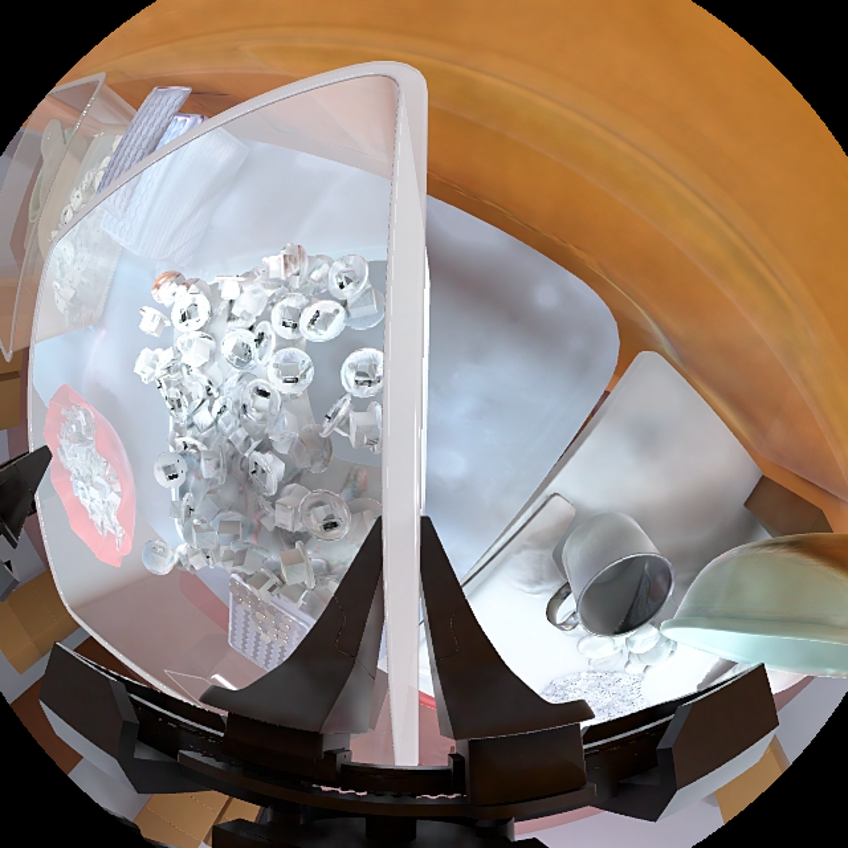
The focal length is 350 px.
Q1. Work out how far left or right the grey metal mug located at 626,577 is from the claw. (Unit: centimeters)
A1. right 21.2 centimeters

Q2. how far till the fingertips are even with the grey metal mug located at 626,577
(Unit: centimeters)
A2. roughly 5.4 centimeters

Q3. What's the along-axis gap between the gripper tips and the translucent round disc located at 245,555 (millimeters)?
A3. roughly 35 millimeters

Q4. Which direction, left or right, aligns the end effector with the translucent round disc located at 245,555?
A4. left

